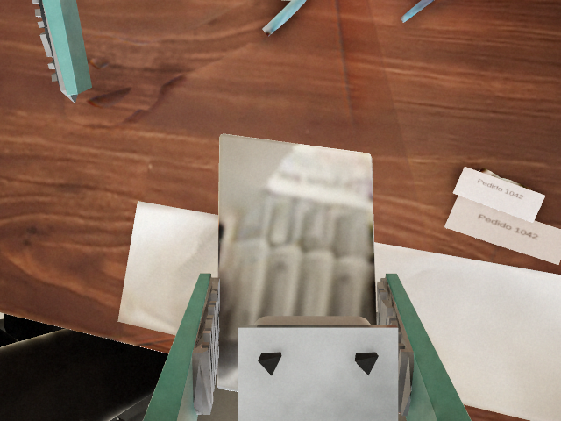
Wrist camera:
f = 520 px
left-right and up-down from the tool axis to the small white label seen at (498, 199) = Right 14.3 cm and down 3.1 cm
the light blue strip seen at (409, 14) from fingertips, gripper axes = Right 8.7 cm, up 8.4 cm and forward 24.3 cm
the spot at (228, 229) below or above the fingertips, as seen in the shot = Above
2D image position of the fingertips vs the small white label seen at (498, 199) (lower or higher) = Lower
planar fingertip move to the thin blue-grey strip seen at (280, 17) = Left 0.6 cm and up 8.0 cm
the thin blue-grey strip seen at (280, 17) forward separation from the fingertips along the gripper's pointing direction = 26.1 cm
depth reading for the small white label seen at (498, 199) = 36.0 cm
